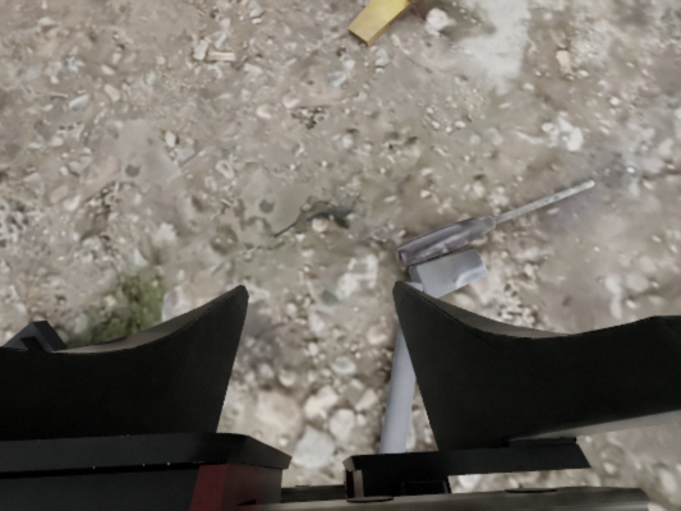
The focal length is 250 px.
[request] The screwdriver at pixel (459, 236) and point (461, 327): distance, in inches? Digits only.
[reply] 8.1
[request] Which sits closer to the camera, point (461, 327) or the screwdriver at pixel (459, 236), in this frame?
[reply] point (461, 327)
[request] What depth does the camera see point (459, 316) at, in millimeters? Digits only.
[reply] 90
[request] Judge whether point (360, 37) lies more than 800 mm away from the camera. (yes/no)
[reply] No.
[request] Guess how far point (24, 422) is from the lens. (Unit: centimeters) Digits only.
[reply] 3.9
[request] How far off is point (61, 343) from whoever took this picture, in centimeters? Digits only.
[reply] 21.9
